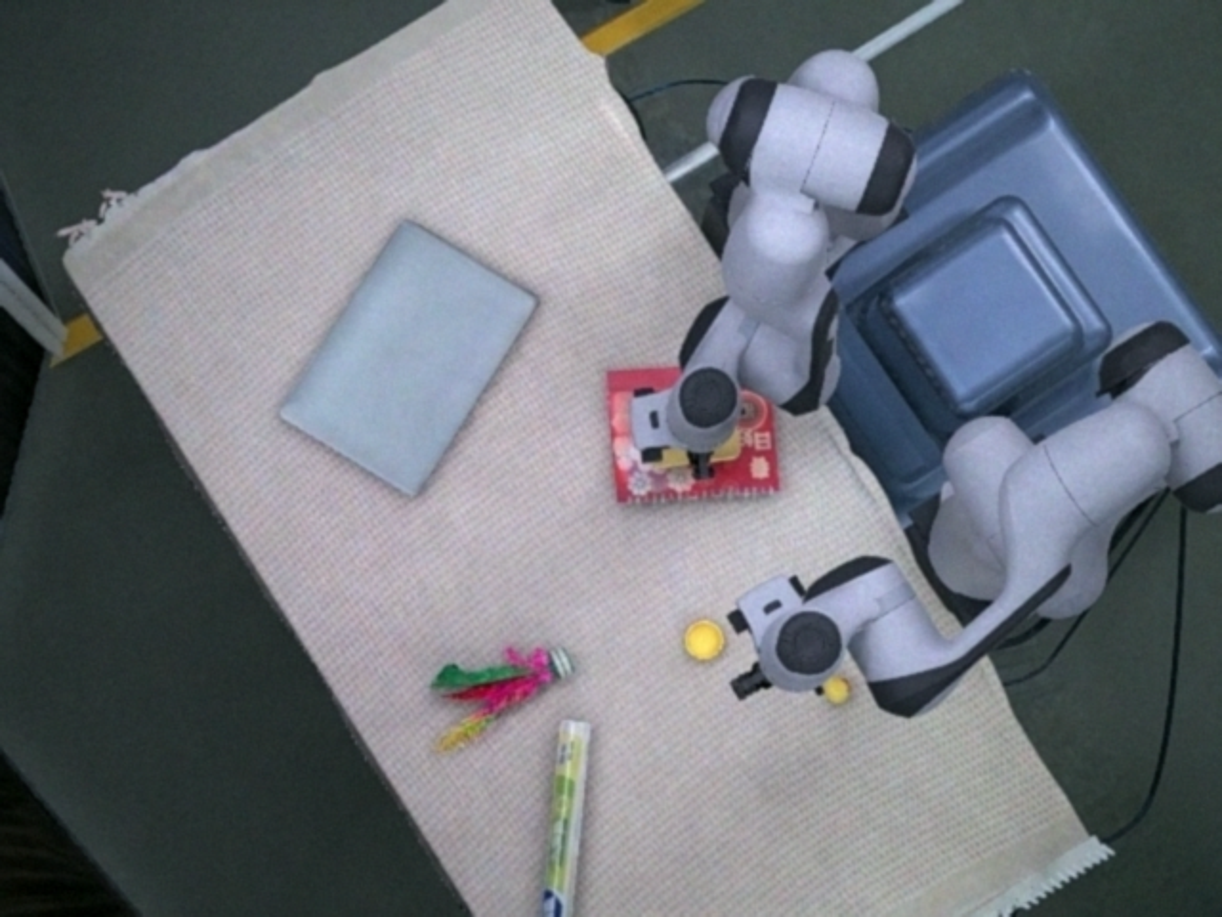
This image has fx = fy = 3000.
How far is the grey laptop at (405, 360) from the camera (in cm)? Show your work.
Actual span ≈ 30.8 cm
Edge pixels: (345, 457), (472, 256)
Span in pixels = sqrt((472 - 345)^2 + (457 - 256)^2) = 238 px
Distance from the camera = focal length * actual span / span in pixels = 3000 * 30.8 / 238 = 388.2 cm
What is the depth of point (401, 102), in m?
3.921
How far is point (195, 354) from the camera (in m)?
3.873
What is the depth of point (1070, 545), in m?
3.188
